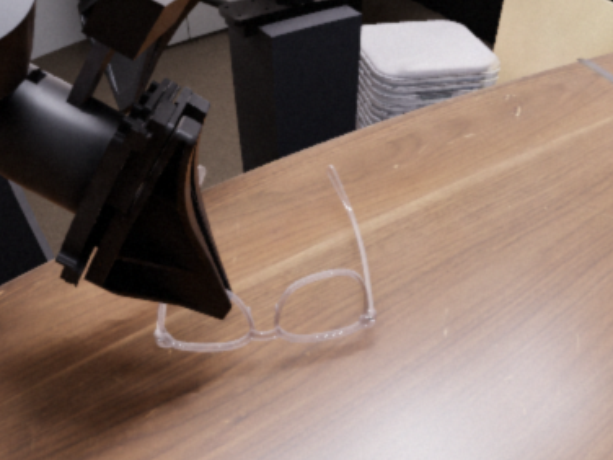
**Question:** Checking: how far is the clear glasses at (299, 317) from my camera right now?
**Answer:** The clear glasses at (299, 317) sits 13.1 inches from the camera.

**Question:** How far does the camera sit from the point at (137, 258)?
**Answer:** The range from the camera to the point at (137, 258) is 11.0 inches.

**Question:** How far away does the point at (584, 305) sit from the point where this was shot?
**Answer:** The distance from the camera to the point at (584, 305) is 14.8 inches.

